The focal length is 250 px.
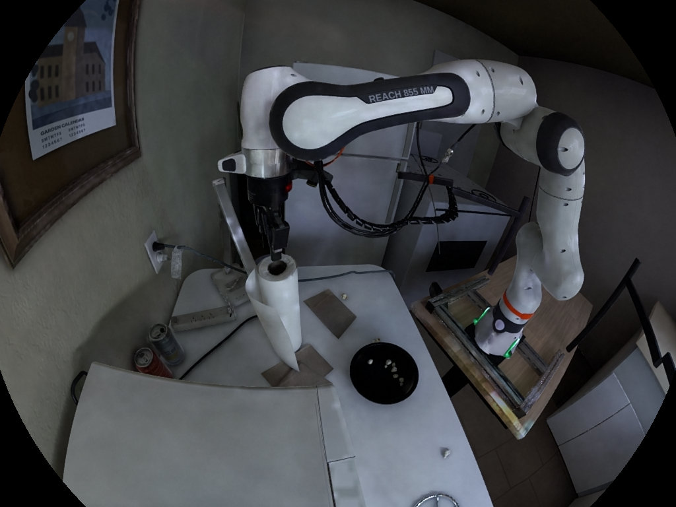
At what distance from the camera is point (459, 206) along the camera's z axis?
1299 mm

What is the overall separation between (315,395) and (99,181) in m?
0.547

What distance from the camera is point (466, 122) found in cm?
30.1

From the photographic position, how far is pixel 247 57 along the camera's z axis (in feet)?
4.766

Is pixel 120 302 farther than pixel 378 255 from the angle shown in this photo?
No

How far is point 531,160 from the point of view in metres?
0.314

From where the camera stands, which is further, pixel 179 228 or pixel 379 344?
pixel 179 228

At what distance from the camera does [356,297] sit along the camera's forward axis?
0.841m

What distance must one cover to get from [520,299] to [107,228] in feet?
3.270

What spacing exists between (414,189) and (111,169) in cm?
143.2

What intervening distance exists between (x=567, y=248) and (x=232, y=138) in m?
2.014

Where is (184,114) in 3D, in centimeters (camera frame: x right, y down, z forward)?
(-58.6, -53.0, 70.8)

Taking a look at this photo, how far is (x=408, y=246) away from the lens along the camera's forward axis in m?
1.498

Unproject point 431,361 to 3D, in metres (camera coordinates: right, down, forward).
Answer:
(0.279, 0.322, 0.651)

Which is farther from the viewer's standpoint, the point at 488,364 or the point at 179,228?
the point at 179,228

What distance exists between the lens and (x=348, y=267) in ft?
3.182

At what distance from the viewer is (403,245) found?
1576 millimetres
